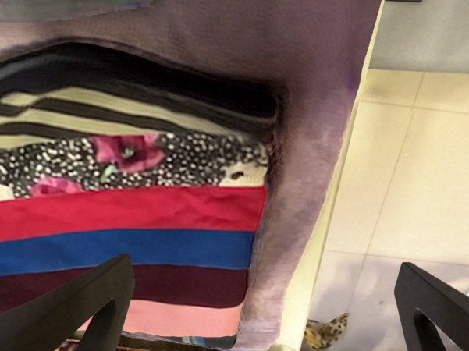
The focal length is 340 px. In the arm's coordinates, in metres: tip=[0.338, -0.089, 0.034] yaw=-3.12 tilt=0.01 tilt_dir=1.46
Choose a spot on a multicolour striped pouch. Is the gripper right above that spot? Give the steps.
Multicolour striped pouch: at (157, 178)
Where the gripper would land: (266, 140)
Error right in the picture ≈ -0.078 m
Error up in the picture ≈ -0.032 m
Picture right, in the arm's axes = (cos(yaw), sin(yaw)) = (cos(-3.12), sin(-3.12)) = (-1.000, -0.022)
Picture up, in the arm's axes = (-sin(yaw), cos(yaw)) = (0.022, -1.000)
Move = error right × picture right + error up × picture up = -0.078 × (-1.000, -0.022) + (-0.032) × (0.022, -1.000) = (0.077, 0.034) m
New position = tip + move = (0.338, -0.089) + (0.077, 0.034) = (0.415, -0.055) m
Length of the move = √(0.077² + 0.034²) = 0.084 m
Lined up (within 0.02 m)? 0.084 ≥ 0.02, so no
